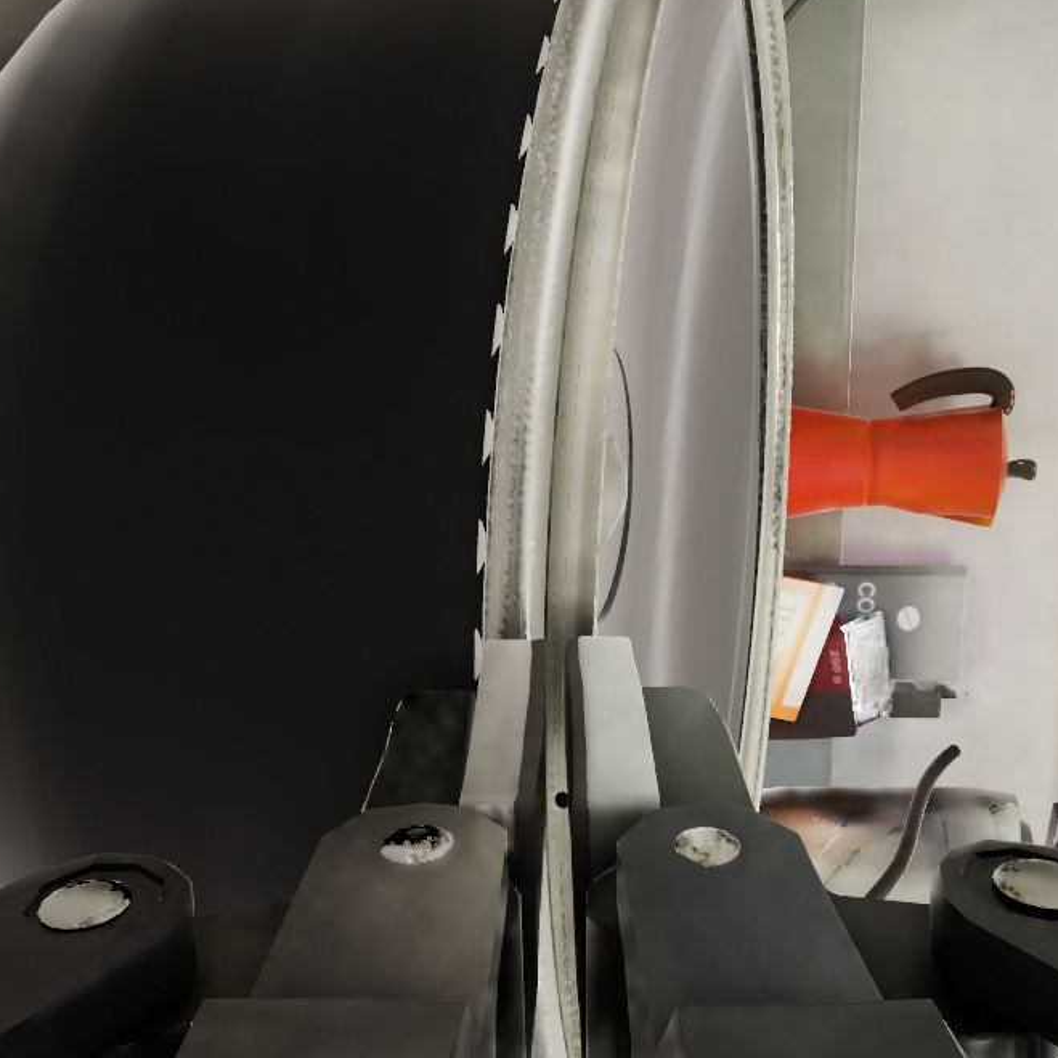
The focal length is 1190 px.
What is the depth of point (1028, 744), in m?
1.103
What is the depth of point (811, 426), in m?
0.985
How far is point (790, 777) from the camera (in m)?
1.156
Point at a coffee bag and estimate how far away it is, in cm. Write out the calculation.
Position in the image: (853, 663)
Edges: (825, 638), (831, 738)
Apparent span = sqrt((831 - 825)^2 + (738 - 638)^2) = 100 px
Real span ≈ 9.2 cm
Distance from the camera = focal length * real span / apparent span = 1190 * 9.2 / 100 = 109.5 cm
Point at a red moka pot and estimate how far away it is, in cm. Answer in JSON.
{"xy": [931, 471], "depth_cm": 95.0}
